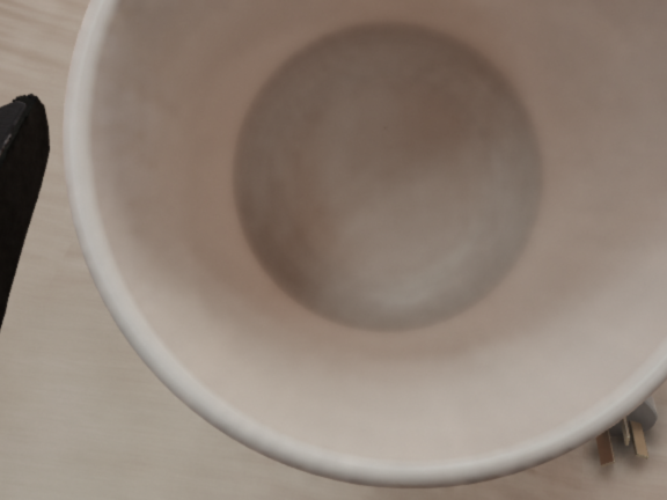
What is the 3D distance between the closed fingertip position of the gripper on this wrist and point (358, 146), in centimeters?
7.1

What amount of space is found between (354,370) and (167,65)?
0.054m

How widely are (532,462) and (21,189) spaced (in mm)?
69

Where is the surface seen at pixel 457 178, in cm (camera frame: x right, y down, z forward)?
(2.6, -1.5, 18.9)

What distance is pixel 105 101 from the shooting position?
101mm

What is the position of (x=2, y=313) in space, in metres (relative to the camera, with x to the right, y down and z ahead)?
(-0.039, 0.007, 0.107)

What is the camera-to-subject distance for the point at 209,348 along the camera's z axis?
0.110m

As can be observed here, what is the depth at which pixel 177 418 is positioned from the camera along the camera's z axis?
399 mm

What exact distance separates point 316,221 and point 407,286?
2.4 cm

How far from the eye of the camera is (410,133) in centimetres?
18.9

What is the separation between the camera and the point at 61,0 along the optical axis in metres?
0.581

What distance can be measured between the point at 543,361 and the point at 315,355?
0.039m

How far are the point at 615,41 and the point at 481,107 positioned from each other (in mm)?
66

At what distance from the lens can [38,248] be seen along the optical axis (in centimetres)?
45.6

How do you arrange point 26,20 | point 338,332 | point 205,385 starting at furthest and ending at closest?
point 26,20 > point 338,332 > point 205,385

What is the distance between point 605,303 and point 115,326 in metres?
0.340

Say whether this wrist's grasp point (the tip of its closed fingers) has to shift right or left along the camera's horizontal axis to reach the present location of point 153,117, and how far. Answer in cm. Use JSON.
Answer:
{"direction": "left", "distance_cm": 3.6}

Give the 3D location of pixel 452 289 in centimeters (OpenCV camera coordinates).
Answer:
(2.5, 0.8, 18.8)

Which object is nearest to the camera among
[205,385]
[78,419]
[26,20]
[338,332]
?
[205,385]

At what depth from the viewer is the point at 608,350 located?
10.7 centimetres

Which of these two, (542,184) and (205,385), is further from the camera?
(542,184)

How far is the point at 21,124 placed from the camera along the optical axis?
0.113 m

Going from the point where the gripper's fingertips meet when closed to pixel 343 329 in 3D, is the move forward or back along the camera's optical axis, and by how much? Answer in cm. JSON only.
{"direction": "forward", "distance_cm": 5.8}

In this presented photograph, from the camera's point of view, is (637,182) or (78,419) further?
(78,419)

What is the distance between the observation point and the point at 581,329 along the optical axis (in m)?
0.121

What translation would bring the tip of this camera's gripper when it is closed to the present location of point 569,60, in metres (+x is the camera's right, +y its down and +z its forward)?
(0.026, -0.017, 0.023)
